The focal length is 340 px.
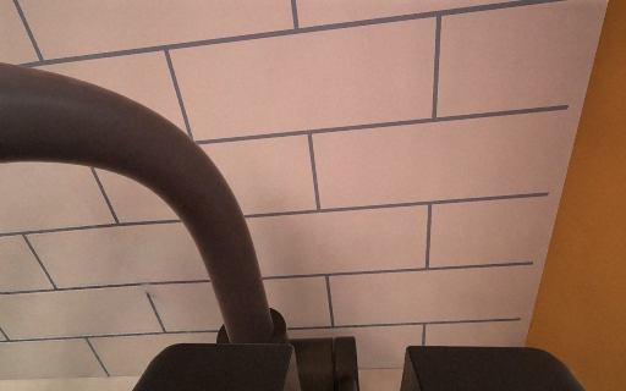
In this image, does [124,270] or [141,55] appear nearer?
[141,55]

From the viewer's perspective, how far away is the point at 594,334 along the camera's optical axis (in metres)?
0.134

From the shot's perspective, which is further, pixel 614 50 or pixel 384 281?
pixel 384 281

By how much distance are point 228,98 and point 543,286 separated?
0.170 metres

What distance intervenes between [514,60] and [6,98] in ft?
0.480

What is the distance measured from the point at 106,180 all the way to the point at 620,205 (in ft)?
0.659

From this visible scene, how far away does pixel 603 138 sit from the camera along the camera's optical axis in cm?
12.1

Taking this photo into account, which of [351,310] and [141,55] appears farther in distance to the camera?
[351,310]

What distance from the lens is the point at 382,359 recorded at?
0.202 m

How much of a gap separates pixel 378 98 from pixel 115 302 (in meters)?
0.175

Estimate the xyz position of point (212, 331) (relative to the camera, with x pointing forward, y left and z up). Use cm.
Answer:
(19.7, 5.8, -7.8)

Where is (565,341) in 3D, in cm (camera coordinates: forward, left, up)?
(15.3, -11.2, -6.5)

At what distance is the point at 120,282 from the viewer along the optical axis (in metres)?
0.184

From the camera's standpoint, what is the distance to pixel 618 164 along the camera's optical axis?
0.116 metres

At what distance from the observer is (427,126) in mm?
137

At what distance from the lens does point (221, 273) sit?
129mm

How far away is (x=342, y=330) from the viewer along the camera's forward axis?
19.2 cm
